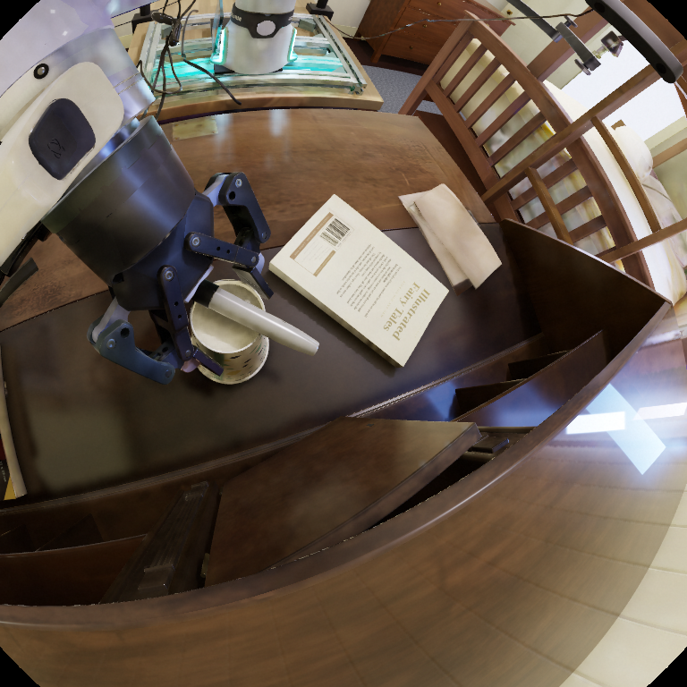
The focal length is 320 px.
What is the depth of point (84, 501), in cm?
23.9
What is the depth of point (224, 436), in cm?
31.3
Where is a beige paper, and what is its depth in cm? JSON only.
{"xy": [447, 233], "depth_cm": 46.2}
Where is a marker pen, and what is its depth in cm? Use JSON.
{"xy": [288, 339], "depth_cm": 22.5}
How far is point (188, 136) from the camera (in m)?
0.40
